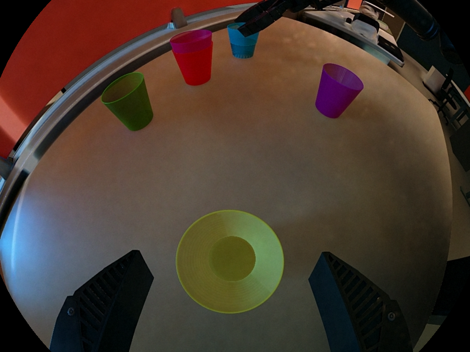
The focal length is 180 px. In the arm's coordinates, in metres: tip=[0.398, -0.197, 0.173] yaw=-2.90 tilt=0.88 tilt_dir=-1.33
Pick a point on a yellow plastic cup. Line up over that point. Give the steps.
Yellow plastic cup: pixel (235, 250)
Where the gripper would land: (232, 250)
Offset right in the image ~ 0.003 m
Offset up in the image ~ 0.000 m
Image right, in the arm's axes = (cos(yaw), sin(yaw)) = (cos(-2.90), sin(-2.90)) = (-0.971, -0.239)
Image up, in the arm's axes = (-sin(yaw), cos(yaw)) = (0.239, -0.971)
Move = offset right * image right + offset up * image up = 0.003 * (-0.971, -0.239) + 0.000 * (0.239, -0.971) = (-0.003, -0.001) m
New position = tip + move = (0.398, -0.197) + (-0.003, -0.001) = (0.395, -0.198) m
Length of the move = sqrt((-0.003)**2 + (-0.001)**2) = 0.003 m
Lined up before moving (within 0.02 m)? 0.003 < 0.02, so yes
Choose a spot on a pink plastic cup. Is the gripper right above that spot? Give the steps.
Pink plastic cup: pixel (204, 36)
Where the gripper would land: (232, 250)
Offset right in the image ~ -0.057 m
Offset up in the image ~ 0.352 m
Image right, in the arm's axes = (cos(yaw), sin(yaw)) = (cos(-2.90), sin(-2.90)) = (-0.971, -0.239)
Image up, in the arm's axes = (-sin(yaw), cos(yaw)) = (0.239, -0.971)
Move = offset right * image right + offset up * image up = -0.057 * (-0.971, -0.239) + 0.352 * (0.239, -0.971) = (0.139, -0.328) m
New position = tip + move = (0.398, -0.197) + (0.139, -0.328) = (0.537, -0.525) m
Length of the move = sqrt(0.139**2 + (-0.328)**2) = 0.356 m
Lined up (within 0.02 m)? 0.356 >= 0.02, so no
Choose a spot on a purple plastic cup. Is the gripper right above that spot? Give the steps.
Purple plastic cup: pixel (330, 104)
Where the gripper would land: (232, 250)
Offset right in the image ~ 0.163 m
Offset up in the image ~ 0.211 m
Image right, in the arm's axes = (cos(yaw), sin(yaw)) = (cos(-2.90), sin(-2.90)) = (-0.971, -0.239)
Image up, in the arm's axes = (-sin(yaw), cos(yaw)) = (0.239, -0.971)
Move = offset right * image right + offset up * image up = 0.163 * (-0.971, -0.239) + 0.211 * (0.239, -0.971) = (-0.108, -0.244) m
New position = tip + move = (0.398, -0.197) + (-0.108, -0.244) = (0.290, -0.441) m
Length of the move = sqrt((-0.108)**2 + (-0.244)**2) = 0.267 m
Lined up (within 0.02 m)? 0.267 >= 0.02, so no
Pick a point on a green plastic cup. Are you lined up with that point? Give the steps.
Green plastic cup: pixel (124, 90)
Where the gripper would land: (232, 250)
Offset right in the image ~ -0.191 m
Offset up in the image ~ 0.236 m
Image right, in the arm's axes = (cos(yaw), sin(yaw)) = (cos(-2.90), sin(-2.90)) = (-0.971, -0.239)
Image up, in the arm's axes = (-sin(yaw), cos(yaw)) = (0.239, -0.971)
Move = offset right * image right + offset up * image up = -0.191 * (-0.971, -0.239) + 0.236 * (0.239, -0.971) = (0.242, -0.184) m
New position = tip + move = (0.398, -0.197) + (0.242, -0.184) = (0.640, -0.381) m
Length of the move = sqrt(0.242**2 + (-0.184)**2) = 0.304 m
Lined up (within 0.02 m)? 0.304 >= 0.02, so no
